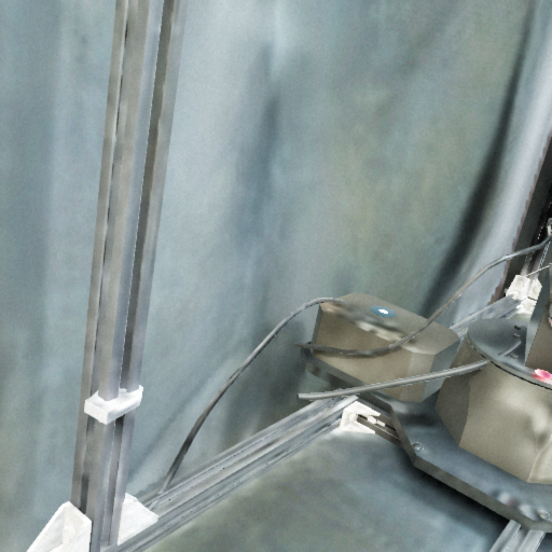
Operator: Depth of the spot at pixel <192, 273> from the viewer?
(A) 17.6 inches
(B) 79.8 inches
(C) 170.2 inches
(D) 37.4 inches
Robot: A
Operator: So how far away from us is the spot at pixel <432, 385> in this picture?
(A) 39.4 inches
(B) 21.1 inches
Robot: B
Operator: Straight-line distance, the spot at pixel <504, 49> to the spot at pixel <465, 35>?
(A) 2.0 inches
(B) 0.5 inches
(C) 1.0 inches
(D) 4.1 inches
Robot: A
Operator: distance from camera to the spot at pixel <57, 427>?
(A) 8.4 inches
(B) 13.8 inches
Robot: B
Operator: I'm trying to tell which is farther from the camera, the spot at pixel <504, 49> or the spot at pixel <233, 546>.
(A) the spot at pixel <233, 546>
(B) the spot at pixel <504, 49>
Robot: B
